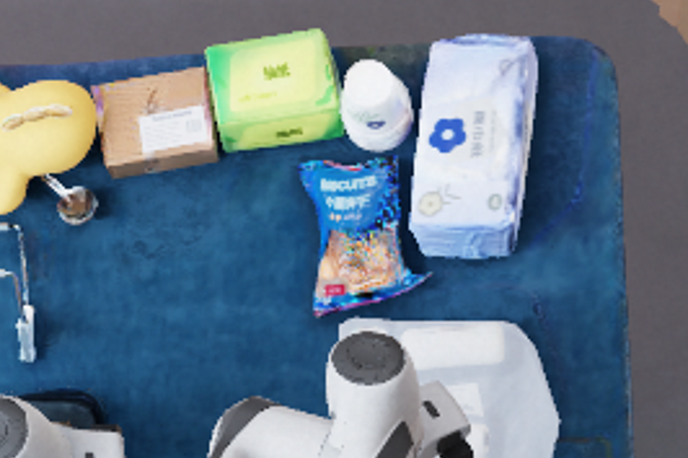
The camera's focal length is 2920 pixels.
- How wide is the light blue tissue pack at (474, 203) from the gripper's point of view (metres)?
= 0.12
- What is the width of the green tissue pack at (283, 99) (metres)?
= 0.13
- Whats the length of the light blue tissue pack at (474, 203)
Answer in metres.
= 0.24
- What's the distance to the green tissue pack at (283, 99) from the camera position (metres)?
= 3.14
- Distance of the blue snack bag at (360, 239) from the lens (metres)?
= 3.13
